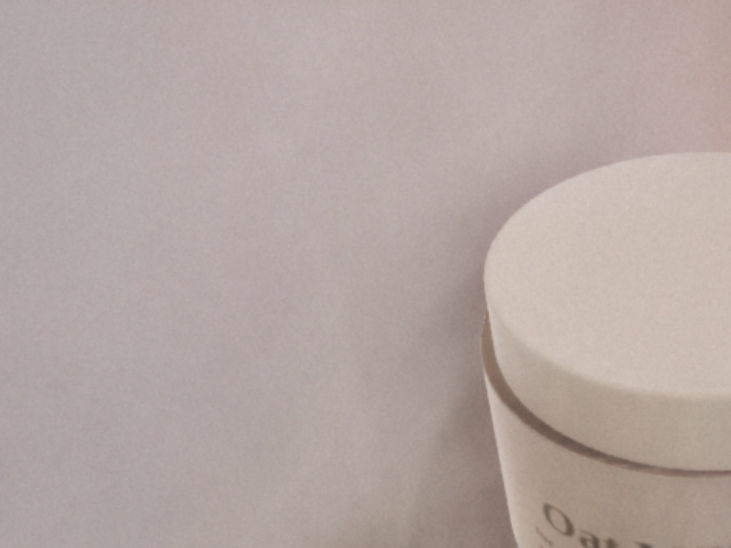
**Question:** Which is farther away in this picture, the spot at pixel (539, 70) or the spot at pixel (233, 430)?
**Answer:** The spot at pixel (539, 70), it's more distant.

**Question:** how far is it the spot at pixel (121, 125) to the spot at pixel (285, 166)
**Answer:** 1 inch

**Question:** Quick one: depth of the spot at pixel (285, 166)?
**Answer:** Approximately 5 inches.

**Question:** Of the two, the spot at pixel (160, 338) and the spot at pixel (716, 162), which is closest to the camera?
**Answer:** The spot at pixel (160, 338) sits closer.

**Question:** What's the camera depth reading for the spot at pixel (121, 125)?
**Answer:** That's 4 inches.

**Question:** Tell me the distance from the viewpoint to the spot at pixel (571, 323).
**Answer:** 5 inches from the camera.

